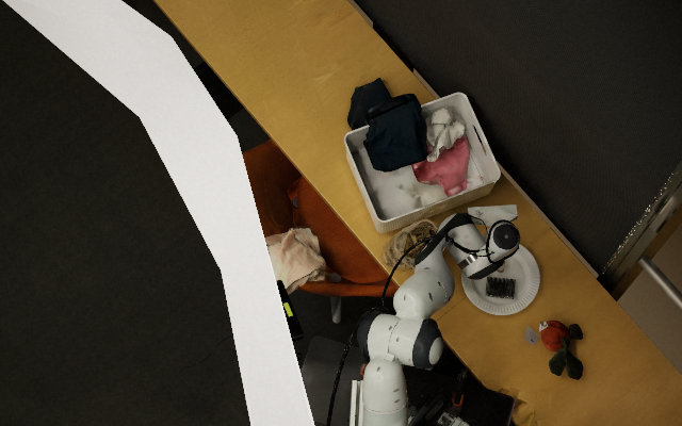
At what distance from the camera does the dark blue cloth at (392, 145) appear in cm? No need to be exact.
437 centimeters.
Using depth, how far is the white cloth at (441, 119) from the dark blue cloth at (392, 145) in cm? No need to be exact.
16 centimeters.
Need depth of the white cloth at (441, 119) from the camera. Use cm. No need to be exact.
439 centimeters.
